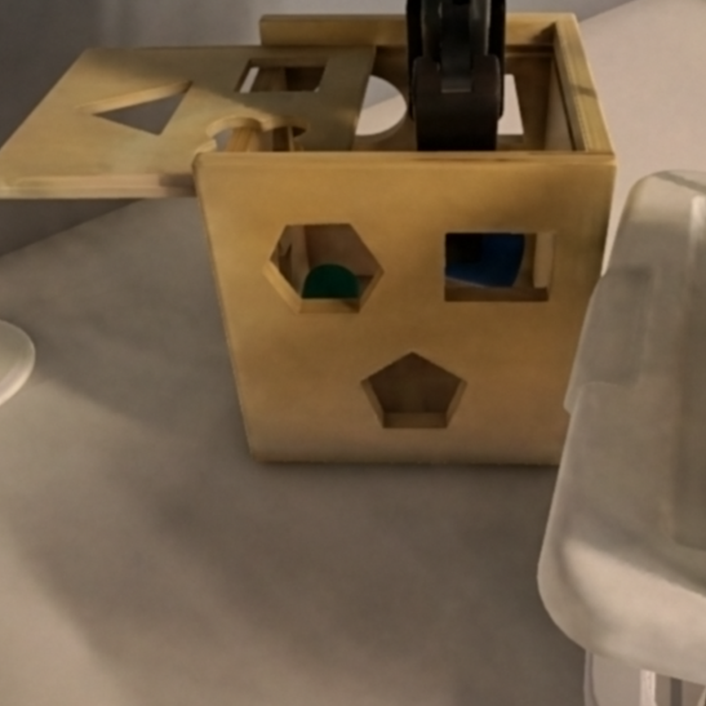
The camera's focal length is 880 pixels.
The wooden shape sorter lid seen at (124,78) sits 38.8 cm from the camera.
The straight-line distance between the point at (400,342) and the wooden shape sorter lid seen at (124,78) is 16.9 cm.
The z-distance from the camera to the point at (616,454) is 20.2 cm.
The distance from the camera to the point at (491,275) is 38.0 cm.
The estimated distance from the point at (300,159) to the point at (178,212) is 27.3 cm.
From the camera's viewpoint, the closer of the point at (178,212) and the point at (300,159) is the point at (300,159).
